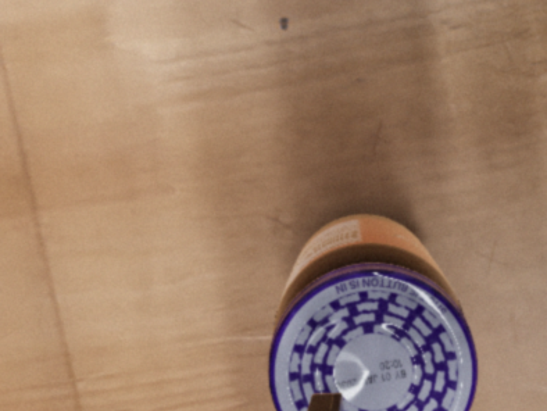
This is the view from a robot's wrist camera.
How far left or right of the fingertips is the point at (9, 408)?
left by 22.3 cm
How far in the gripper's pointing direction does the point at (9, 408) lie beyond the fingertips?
15.9 cm
